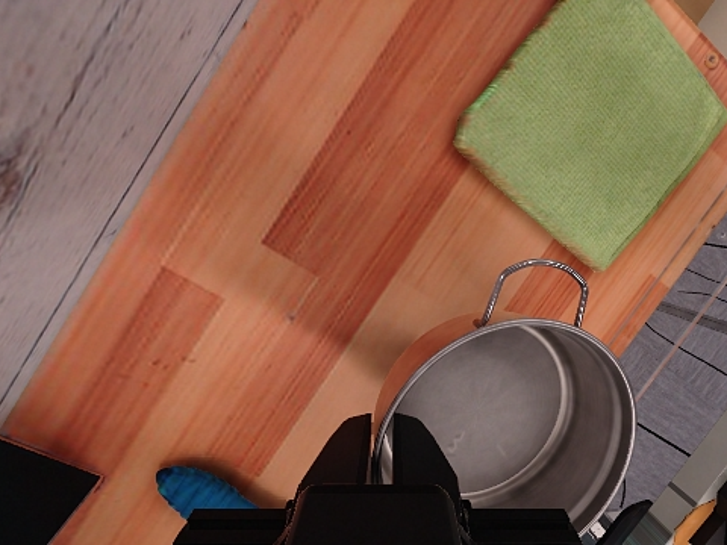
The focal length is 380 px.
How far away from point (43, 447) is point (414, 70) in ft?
0.794

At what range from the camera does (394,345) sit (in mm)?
193

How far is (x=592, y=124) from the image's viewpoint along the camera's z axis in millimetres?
172

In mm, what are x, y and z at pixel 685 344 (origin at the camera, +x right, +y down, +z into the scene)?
(922, 206, 1012)

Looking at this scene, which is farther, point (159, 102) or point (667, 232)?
point (667, 232)

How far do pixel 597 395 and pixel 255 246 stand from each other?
15.8cm

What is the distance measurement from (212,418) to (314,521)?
0.147m

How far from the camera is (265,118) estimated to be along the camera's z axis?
0.166 meters

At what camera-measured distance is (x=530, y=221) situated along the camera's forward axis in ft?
0.611

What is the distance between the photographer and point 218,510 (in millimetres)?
104

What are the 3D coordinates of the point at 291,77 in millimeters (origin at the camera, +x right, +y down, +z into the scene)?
(-30, -83, 163)

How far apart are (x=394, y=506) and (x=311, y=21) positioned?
0.175 metres

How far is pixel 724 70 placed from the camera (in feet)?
0.589

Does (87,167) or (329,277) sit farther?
(329,277)

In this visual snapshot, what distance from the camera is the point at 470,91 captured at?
0.171 m

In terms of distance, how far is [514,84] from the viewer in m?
0.165

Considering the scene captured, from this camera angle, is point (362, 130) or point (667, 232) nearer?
point (362, 130)

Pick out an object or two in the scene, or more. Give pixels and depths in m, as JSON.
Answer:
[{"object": "green cloth", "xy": [594, 144], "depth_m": 0.174}]
